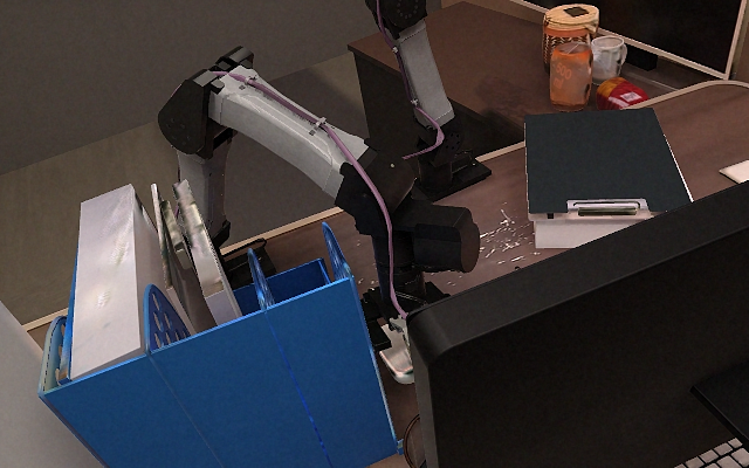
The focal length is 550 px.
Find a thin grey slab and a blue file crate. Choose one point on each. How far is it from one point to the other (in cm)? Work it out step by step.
Thin grey slab: at (213, 302), depth ≈ 48.7 cm
Blue file crate: at (242, 378), depth ≈ 51.9 cm
Offset in the image plane ≈ 7.7 cm
Depth offset = 51.9 - 48.7 = 3.2 cm
Distance = √(offset in the image plane² + depth offset²) = √(7.7² + 3.2²) = 8.3 cm
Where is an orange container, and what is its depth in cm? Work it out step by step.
Location: (576, 78)
Edges: (550, 76), (591, 76)
Size in pixels = 591 - 550 = 41 px
Actual size ≈ 10.3 cm
Depth = focal length · actual size / size in pixels = 550 · 10.3 / 41 = 138.2 cm
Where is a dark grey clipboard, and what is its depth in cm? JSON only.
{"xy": [605, 163], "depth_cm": 94.1}
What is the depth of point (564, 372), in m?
0.322
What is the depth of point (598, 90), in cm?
143.0
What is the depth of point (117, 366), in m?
0.459
